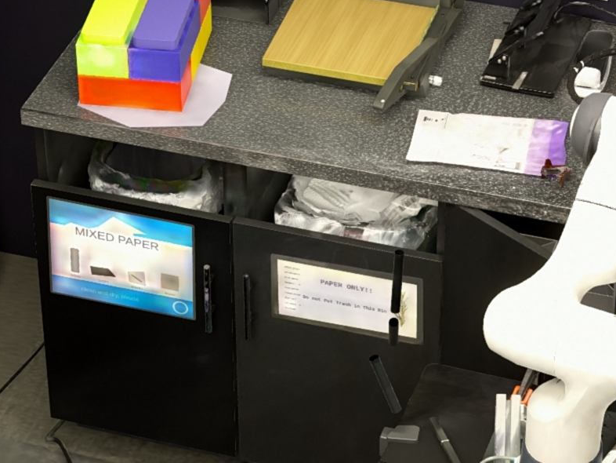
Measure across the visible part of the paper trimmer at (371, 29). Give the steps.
True span ~ 31.2 cm
Opposite edges: (290, 6), (441, 50)
Span in pixels = sqrt((441 - 290)**2 + (50 - 6)**2) = 157 px
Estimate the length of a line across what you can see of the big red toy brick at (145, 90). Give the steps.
True span ~ 20.9 cm
Opposite edges: (79, 101), (191, 83)
Span in pixels = sqrt((191 - 79)**2 + (101 - 83)**2) = 113 px
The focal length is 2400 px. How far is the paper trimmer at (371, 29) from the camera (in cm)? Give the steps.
Depth = focal length * true span / span in pixels = 2400 * 31.2 / 157 = 476.9 cm
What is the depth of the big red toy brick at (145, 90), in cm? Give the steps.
Depth = focal length * true span / span in pixels = 2400 * 20.9 / 113 = 443.9 cm
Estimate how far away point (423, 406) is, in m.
3.903
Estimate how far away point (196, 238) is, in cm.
448.8
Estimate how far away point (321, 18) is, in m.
4.572
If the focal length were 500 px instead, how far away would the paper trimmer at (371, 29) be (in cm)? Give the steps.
Depth = focal length * true span / span in pixels = 500 * 31.2 / 157 = 99.4 cm
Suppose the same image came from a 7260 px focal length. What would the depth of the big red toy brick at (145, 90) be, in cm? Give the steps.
Depth = focal length * true span / span in pixels = 7260 * 20.9 / 113 = 1342.8 cm
